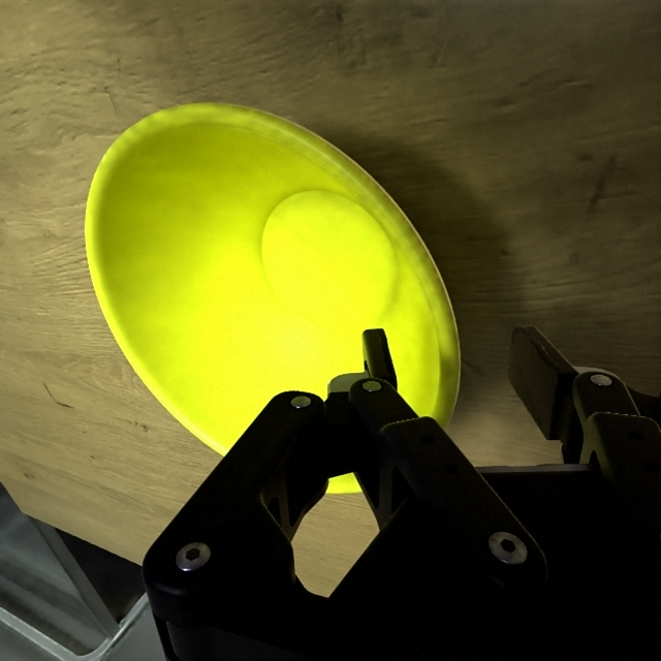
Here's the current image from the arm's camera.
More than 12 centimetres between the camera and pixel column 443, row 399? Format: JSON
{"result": true}

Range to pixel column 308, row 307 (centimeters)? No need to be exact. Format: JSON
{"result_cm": 27}

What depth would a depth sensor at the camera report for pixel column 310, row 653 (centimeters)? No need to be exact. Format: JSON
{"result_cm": 7}

